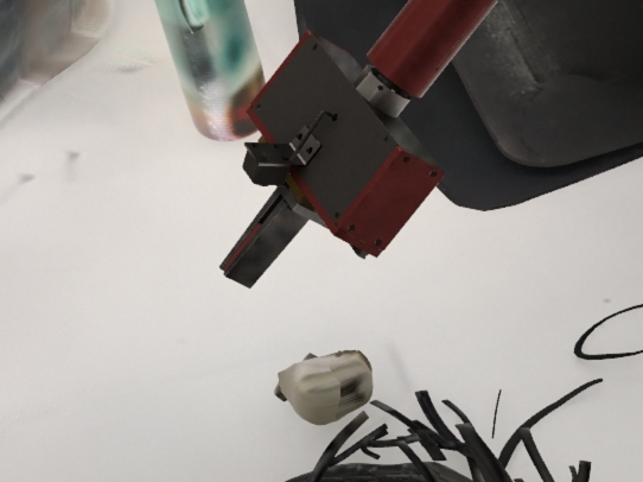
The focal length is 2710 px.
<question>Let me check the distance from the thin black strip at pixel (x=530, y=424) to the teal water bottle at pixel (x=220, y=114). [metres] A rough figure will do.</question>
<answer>0.4m</answer>
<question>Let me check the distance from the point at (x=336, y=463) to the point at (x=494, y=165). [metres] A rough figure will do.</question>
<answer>0.4m</answer>
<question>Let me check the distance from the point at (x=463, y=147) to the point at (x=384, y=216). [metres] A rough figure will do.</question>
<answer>0.5m</answer>
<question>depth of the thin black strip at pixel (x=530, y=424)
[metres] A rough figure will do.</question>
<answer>2.0m</answer>
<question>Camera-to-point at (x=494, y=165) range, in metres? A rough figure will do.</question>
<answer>2.2m</answer>
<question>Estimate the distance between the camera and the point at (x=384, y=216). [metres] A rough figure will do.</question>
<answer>1.8m</answer>
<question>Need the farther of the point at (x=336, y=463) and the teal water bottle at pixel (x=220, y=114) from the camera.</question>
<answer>The teal water bottle at pixel (x=220, y=114)</answer>
